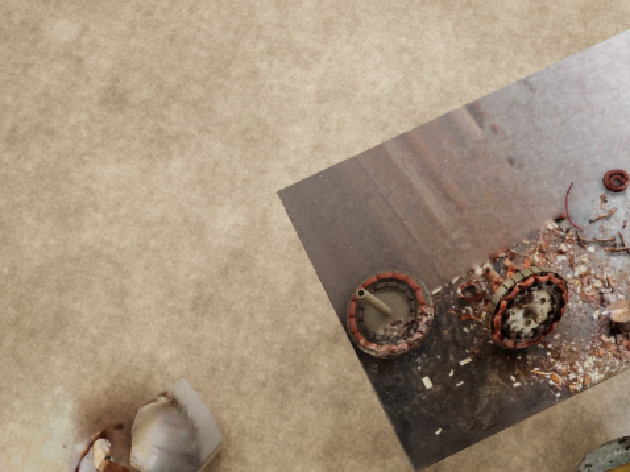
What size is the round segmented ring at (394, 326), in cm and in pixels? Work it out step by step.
Real size ≈ 15.5 cm
Edges: (390, 268), (390, 358)
Apparent size = 358 - 268 = 90 px
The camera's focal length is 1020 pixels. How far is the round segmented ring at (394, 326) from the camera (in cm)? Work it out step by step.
Distance = focal length * real size / apparent size = 1020 * 15.5 / 90 = 175.7 cm
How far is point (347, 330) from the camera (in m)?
1.78
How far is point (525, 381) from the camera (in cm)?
172.6
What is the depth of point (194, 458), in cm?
248.2
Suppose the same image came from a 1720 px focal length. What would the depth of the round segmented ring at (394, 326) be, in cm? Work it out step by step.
Distance = focal length * real size / apparent size = 1720 * 15.5 / 90 = 296.2 cm
